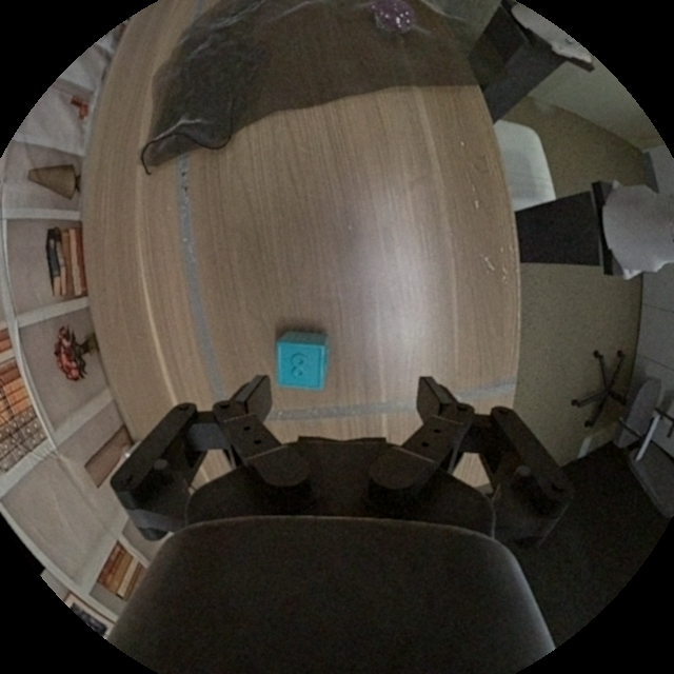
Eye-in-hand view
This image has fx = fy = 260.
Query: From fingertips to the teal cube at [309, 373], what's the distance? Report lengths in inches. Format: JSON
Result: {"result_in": 5.8}
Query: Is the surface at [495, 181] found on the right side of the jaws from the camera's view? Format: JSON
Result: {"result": true}
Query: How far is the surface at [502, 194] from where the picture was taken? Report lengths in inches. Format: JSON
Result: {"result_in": 11.0}
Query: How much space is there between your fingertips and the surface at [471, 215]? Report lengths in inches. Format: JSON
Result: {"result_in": 11.5}
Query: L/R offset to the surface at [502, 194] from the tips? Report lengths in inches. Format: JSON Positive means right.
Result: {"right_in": 8.7}
